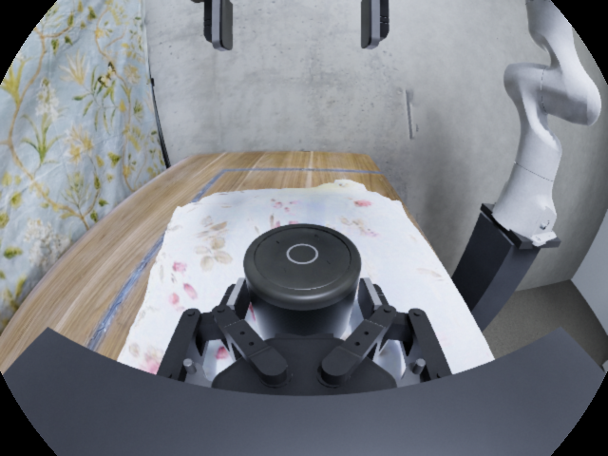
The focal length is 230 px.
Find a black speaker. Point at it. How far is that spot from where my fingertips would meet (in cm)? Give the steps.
Where the fingertips would meet: pixel (304, 284), depth ≈ 17.9 cm
Black speaker: pixel (280, 261), depth ≈ 14.5 cm
Ahead = object depth - fingertip depth = 14.5 - 17.9 = -3.4 cm
Right of the fingertips ≈ -1.5 cm
Down from the fingertips ≈ -2.3 cm
Total distance = √(ahead² + right² + down²) = √((-3.4)² + (-1.5)² + (-2.3)²) = 4.4 cm
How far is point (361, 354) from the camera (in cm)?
9.1
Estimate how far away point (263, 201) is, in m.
0.33
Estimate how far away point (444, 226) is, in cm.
98.3
